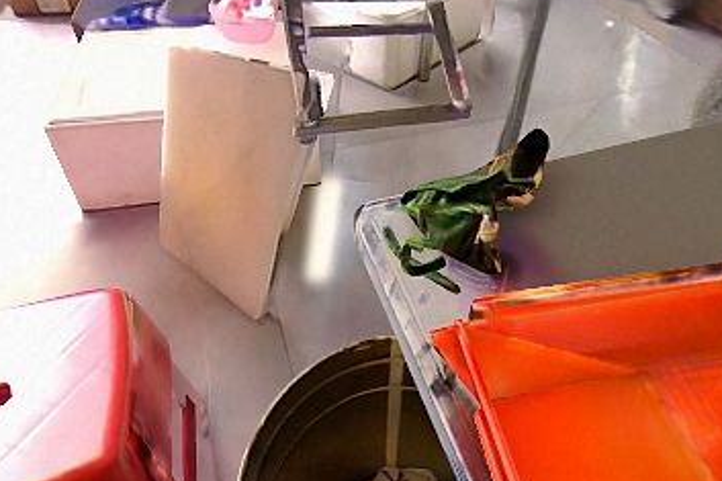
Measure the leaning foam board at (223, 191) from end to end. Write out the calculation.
Physical size ≈ 44.4 cm
Edge pixels: (206, 280), (251, 57)
Size in pixels = √((251 − 206)² + (280 − 57)²) = 227 px
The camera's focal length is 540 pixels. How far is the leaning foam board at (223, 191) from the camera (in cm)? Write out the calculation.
Depth = focal length × physical size ÷ size in pixels = 540 × 44.4 ÷ 227 = 105.6 cm
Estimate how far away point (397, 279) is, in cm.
42.6
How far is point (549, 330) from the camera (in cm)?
34.1
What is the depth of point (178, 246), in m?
1.103
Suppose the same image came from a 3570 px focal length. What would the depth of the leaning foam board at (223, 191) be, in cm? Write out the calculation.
Depth = focal length × physical size ÷ size in pixels = 3570 × 44.4 ÷ 227 = 698.3 cm
